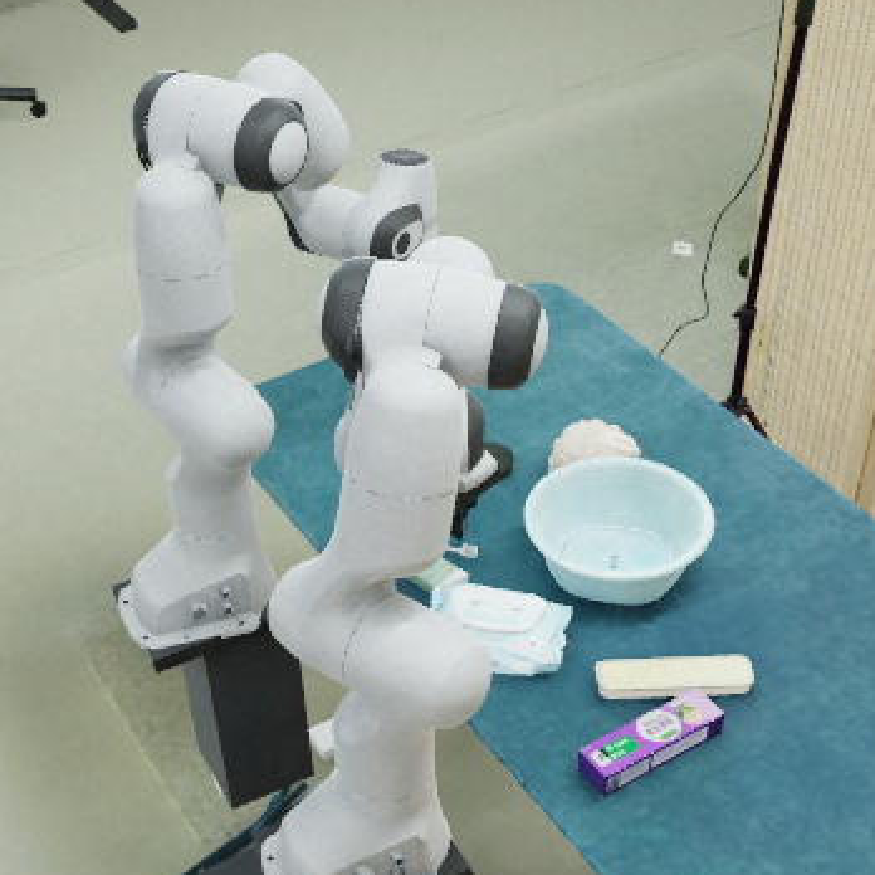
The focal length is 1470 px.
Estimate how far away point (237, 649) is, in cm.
205.5
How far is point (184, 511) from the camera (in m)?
1.92
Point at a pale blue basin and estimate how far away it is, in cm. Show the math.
Pixel: (639, 544)
Opposite edges: (526, 529), (713, 529)
Apparent span = 713 − 526 = 187 px
Real span ≈ 25.1 cm
Depth = focal length × real span / apparent span = 1470 × 25.1 / 187 = 197.3 cm
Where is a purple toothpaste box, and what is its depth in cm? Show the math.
Pixel: (654, 740)
Opposite edges: (585, 776), (716, 705)
Apparent span = √((716 − 585)² + (776 − 705)²) = 149 px
Real span ≈ 19.1 cm
Depth = focal length × real span / apparent span = 1470 × 19.1 / 149 = 188.4 cm
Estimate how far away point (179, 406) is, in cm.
177.9
